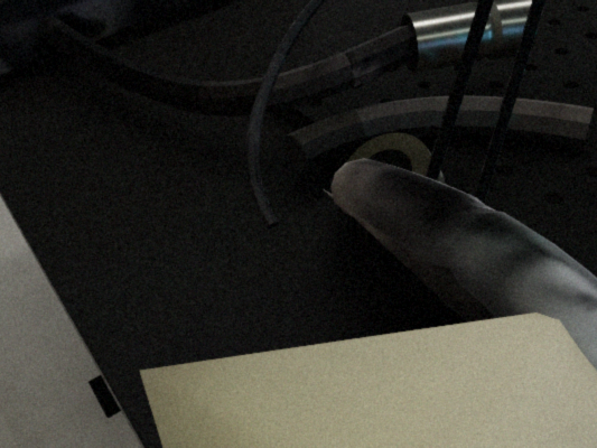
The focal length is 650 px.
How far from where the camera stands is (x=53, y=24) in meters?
0.389

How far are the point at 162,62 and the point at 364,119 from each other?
0.597ft

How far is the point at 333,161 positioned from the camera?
0.312 metres

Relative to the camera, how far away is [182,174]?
0.317 m

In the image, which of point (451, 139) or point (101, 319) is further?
point (451, 139)

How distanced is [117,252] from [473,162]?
15.9 cm

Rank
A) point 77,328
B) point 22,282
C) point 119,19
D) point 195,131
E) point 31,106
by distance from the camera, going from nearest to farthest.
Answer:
point 77,328, point 195,131, point 31,106, point 119,19, point 22,282

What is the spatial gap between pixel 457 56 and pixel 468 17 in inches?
0.67

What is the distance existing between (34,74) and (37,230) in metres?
0.165

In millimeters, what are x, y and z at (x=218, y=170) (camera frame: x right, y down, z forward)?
(-39, -26, 316)

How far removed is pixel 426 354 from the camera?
0.126 meters

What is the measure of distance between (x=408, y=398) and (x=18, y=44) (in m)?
0.368

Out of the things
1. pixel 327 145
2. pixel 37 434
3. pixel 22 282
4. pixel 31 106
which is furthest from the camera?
pixel 22 282

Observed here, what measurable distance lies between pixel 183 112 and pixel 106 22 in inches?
4.33

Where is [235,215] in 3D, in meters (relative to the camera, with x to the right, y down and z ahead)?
(-0.028, -0.004, 0.289)

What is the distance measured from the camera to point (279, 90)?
0.279 meters

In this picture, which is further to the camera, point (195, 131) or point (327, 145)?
point (195, 131)

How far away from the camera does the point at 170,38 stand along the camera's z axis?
43.7 centimetres

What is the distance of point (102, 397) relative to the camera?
1.049 meters

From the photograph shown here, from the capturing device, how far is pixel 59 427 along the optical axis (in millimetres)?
1048

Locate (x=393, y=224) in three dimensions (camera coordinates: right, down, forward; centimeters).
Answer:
(2.7, 0.0, 18.0)

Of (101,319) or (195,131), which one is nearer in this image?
(101,319)

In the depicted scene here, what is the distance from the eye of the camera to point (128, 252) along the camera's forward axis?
10.94 inches
